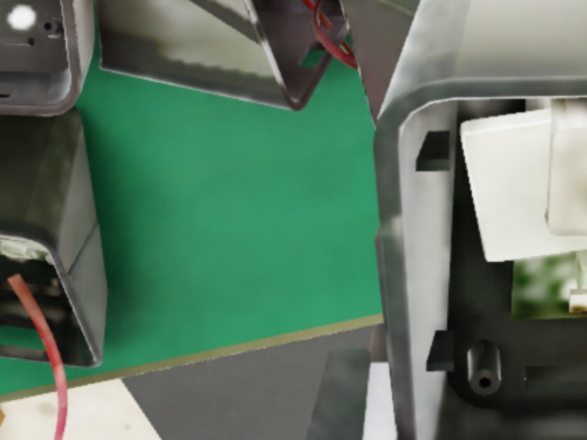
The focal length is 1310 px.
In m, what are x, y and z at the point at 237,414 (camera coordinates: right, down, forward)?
(-0.034, 0.122, 0.822)

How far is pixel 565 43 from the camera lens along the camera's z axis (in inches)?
3.63

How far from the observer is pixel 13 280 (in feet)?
0.995

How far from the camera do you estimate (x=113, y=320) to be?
32.5cm

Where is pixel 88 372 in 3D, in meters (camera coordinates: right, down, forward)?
(-0.051, 0.038, 0.337)

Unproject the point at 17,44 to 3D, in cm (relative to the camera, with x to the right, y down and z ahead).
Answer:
(-4.8, -3.1, 23.9)

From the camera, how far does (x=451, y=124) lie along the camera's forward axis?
12.6 cm

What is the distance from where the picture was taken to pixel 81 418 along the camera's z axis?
1449mm

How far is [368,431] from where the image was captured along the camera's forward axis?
12.3 centimetres

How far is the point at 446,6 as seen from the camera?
0.100m

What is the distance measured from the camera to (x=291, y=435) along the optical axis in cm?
82.5

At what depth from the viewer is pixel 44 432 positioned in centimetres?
147.1
